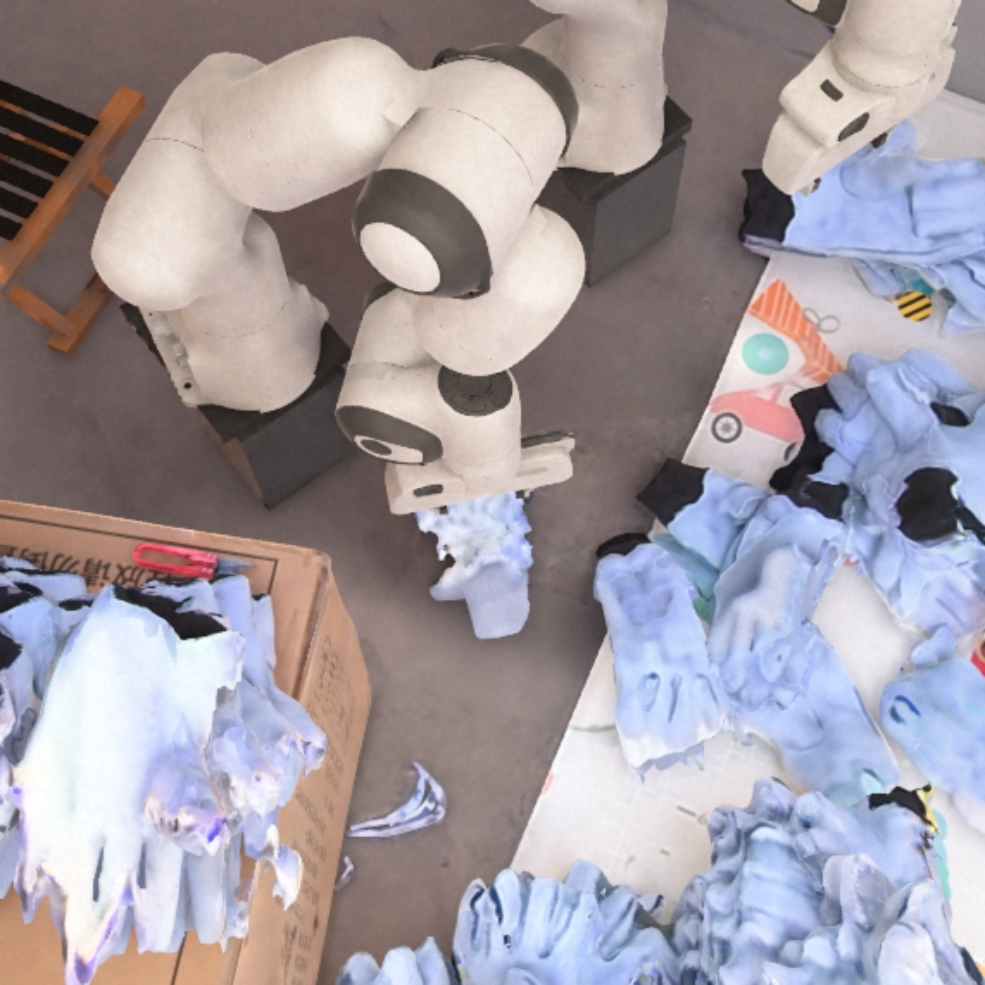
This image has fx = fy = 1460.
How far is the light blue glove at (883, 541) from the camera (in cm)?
162.7
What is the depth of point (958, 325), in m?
1.844
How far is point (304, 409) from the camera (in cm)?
161.7
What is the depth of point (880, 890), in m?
1.259
